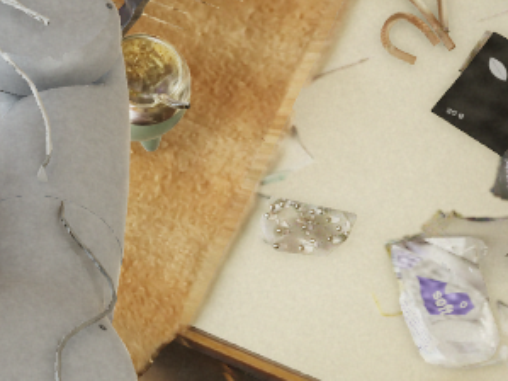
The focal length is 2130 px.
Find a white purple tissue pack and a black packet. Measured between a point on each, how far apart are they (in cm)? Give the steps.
White purple tissue pack: pixel (434, 300), depth ≈ 173.3 cm
Black packet: pixel (505, 109), depth ≈ 181.5 cm
Gap in the image plane ≈ 17.0 cm
Depth gap = 181.5 − 173.3 = 8.2 cm
Distance = √(gap in the image plane² + depth gap²) = √(17.0² + 8.2²) = 18.9 cm
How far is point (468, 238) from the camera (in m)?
1.759
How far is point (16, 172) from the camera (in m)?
1.223
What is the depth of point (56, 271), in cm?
116.3
